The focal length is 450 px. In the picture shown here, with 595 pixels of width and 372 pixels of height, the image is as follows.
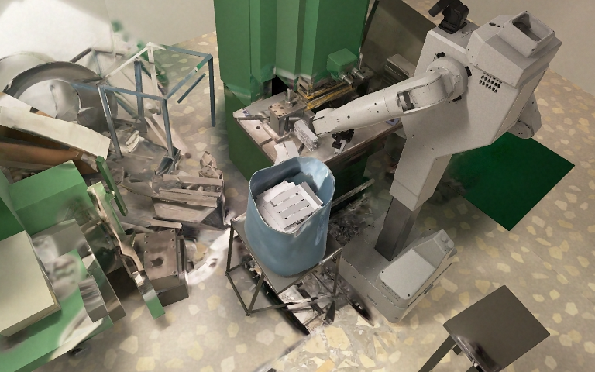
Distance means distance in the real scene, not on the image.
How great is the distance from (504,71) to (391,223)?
115.4 centimetres

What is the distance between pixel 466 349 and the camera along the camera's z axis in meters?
1.917

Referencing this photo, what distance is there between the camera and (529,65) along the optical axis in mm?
1399

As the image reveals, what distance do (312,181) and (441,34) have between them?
0.891 meters

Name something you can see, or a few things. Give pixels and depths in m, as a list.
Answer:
- grey-brown metal blocks (202, 197): 2.776 m
- blue bucket (291, 248): 1.939 m

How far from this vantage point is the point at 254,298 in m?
2.411

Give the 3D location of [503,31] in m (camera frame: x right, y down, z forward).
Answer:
(0.653, -0.488, 1.428)

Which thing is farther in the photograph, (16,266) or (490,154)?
(490,154)

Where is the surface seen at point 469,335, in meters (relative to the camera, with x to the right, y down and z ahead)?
(0.746, 0.646, 1.956)

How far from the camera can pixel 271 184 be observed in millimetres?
2162

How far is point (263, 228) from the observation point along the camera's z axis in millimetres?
1893

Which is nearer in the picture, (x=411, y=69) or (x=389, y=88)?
(x=389, y=88)

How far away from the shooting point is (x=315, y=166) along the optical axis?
2.113 meters

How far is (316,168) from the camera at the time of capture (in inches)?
83.39

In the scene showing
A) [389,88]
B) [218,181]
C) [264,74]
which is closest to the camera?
[389,88]

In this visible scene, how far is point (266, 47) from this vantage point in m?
2.285

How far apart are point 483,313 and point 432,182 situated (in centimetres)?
62.7

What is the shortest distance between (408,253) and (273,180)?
2.818ft
